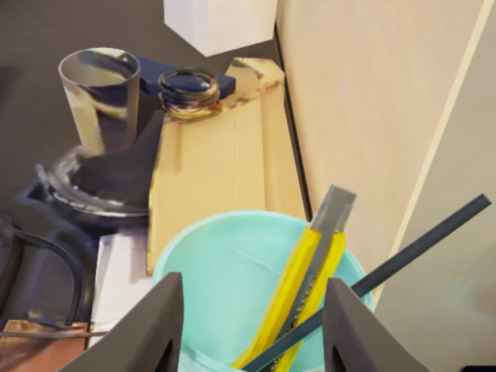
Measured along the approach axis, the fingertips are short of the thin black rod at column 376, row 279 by 5.0 cm.
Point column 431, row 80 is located 11.6 cm from the end effector's fingertips.
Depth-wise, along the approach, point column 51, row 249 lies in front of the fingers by 14.8 cm.
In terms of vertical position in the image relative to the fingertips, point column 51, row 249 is further up.
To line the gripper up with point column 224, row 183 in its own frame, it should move 2.6 cm to the left and 10.4 cm down.
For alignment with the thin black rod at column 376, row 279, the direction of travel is right.
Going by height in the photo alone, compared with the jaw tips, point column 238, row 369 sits lower.
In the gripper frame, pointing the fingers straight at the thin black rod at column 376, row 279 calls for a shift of 4.4 cm to the right and 4.0 cm down.
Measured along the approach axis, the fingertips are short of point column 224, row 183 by 22.3 cm.
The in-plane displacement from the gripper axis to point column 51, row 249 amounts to 12.9 cm to the left and 11.0 cm down.
